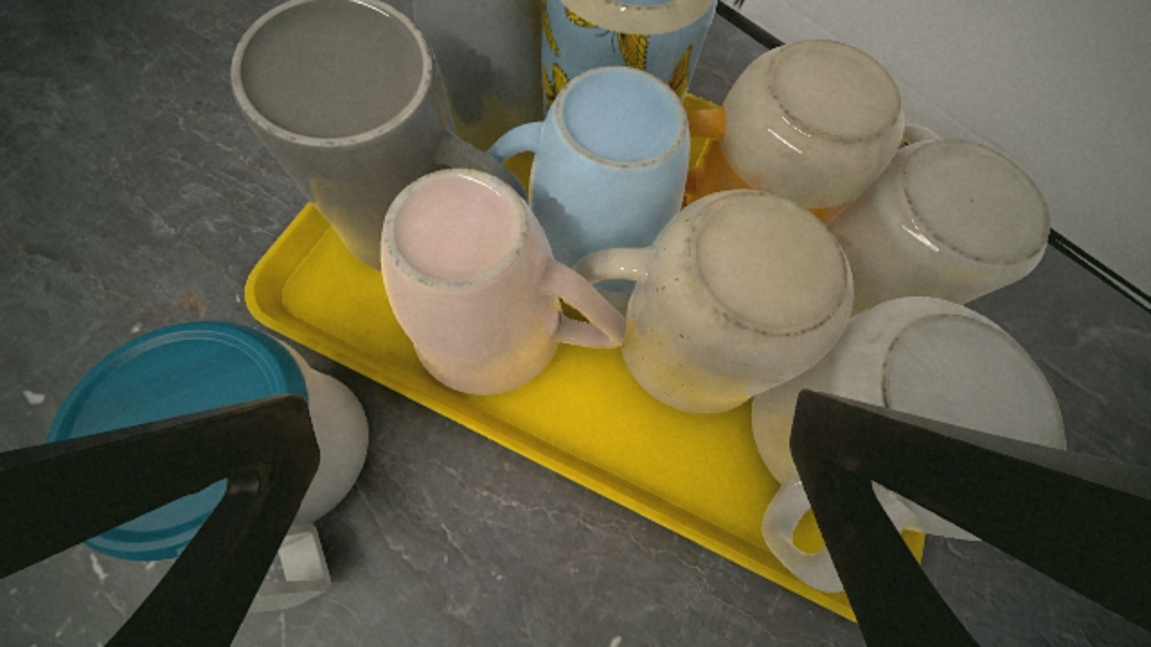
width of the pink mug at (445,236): 7.7 cm
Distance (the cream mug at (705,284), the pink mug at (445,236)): 10.1 cm
